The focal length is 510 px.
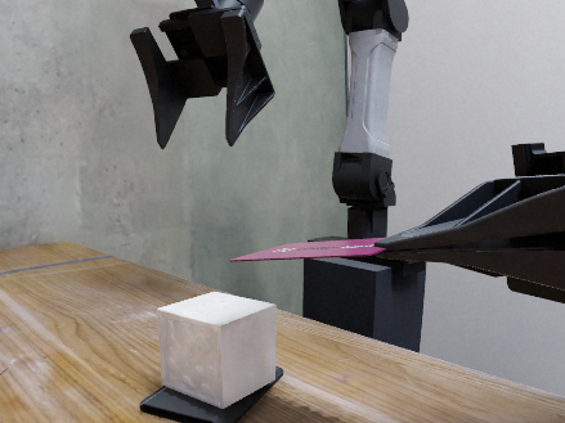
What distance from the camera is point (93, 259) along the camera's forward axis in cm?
77.1

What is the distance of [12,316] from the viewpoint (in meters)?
0.468

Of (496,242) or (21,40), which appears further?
(21,40)

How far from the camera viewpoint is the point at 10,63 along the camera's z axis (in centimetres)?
85.2

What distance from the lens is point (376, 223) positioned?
2.508ft

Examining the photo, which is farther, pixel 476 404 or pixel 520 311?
pixel 520 311

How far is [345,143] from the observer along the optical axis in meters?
0.763

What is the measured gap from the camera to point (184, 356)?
30.0cm

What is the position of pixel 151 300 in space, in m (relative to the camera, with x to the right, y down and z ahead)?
(-0.143, 0.096, 0.542)

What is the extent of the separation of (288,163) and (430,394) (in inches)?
41.80

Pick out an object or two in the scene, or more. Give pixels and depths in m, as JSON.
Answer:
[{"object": "white cube", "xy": [200, 345], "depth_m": 0.289}, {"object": "card holder", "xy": [202, 415], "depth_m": 0.274}, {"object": "pink keycard", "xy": [317, 251], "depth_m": 0.254}]

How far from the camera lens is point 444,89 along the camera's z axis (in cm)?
126.2

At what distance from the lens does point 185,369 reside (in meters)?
0.301

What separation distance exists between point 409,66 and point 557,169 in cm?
117.0

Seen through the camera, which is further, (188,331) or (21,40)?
(21,40)

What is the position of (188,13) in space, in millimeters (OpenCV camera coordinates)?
(-89, -195, 472)

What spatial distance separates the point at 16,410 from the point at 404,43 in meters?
1.308

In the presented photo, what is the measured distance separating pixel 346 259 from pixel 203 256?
0.485m
